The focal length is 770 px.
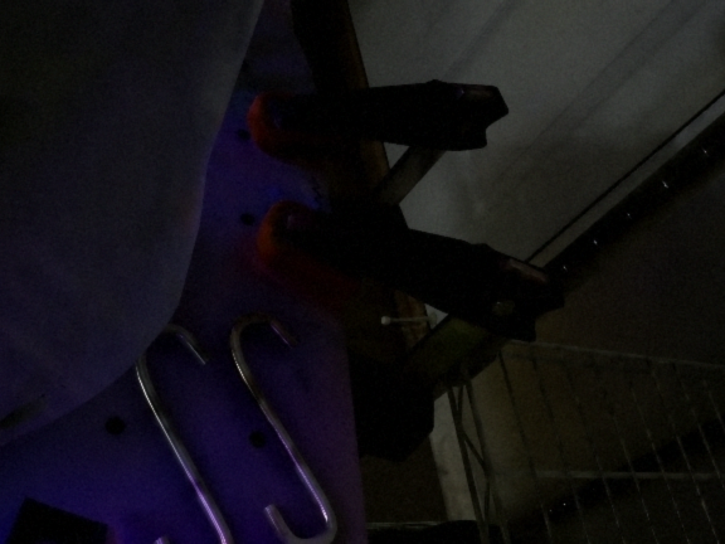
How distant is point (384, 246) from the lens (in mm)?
261

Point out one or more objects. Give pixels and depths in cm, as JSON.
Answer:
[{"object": "wire rack", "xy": [477, 359], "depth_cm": 50.2}, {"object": "steel hook", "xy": [204, 493], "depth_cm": 20.1}]

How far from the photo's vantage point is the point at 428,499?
3.743ft

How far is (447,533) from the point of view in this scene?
2.711 feet

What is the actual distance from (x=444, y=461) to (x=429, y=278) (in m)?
0.942

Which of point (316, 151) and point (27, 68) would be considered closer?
point (27, 68)

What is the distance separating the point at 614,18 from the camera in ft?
3.288

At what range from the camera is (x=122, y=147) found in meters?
0.112

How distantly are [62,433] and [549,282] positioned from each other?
0.542 ft

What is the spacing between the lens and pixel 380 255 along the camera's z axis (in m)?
0.264

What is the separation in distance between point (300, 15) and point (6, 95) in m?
1.668

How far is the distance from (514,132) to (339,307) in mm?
938

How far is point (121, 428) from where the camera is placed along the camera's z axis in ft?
0.672

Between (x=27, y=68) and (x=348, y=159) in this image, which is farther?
(x=348, y=159)

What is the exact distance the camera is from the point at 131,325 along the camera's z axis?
0.162 metres

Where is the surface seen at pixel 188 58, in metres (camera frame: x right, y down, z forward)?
(-0.025, -0.031, 0.111)

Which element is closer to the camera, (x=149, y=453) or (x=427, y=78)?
(x=149, y=453)

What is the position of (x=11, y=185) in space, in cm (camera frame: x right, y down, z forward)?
(-4.3, -1.1, 9.6)
